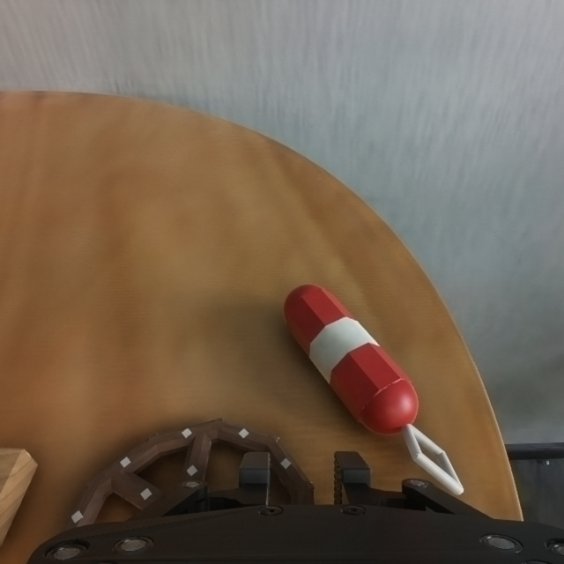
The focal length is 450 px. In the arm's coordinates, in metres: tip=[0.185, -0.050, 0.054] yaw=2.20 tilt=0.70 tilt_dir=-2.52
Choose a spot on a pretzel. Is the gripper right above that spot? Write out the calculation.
Pretzel: pixel (181, 440)
Where the gripper would land: (301, 490)
Error right in the image ≈ -0.040 m
Error up in the image ≈ 0.016 m
Image right, in the arm's axes = (cos(yaw), sin(yaw)) = (cos(2.20), sin(2.20)) = (-0.589, 0.808)
Image up, in the arm's axes = (-sin(yaw), cos(yaw)) = (-0.808, -0.589)
Move = error right × image right + error up × image up = -0.040 × (-0.589, 0.808) + 0.016 × (-0.808, -0.589) = (0.011, -0.042) m
New position = tip + move = (0.185, -0.050) + (0.011, -0.042) = (0.196, -0.092) m
Length of the move = √(0.011² + (-0.042)²) = 0.043 m
Lined up (within 0.02 m)? 0.043 ≥ 0.02, so no
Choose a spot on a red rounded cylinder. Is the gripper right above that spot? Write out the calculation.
Red rounded cylinder: pixel (346, 368)
Where the gripper would land: (301, 490)
Error right in the image ≈ 0.016 m
Error up in the image ≈ 0.036 m
Image right, in the arm's axes = (cos(yaw), sin(yaw)) = (cos(2.20), sin(2.20)) = (-0.589, 0.808)
Image up, in the arm's axes = (-sin(yaw), cos(yaw)) = (-0.808, -0.589)
Move = error right × image right + error up × image up = 0.016 × (-0.589, 0.808) + 0.036 × (-0.808, -0.589) = (-0.039, -0.008) m
New position = tip + move = (0.185, -0.050) + (-0.039, -0.008) = (0.146, -0.058) m
Length of the move = √((-0.039)² + (-0.008)²) = 0.040 m
Lined up (within 0.02 m)? 0.040 ≥ 0.02, so no
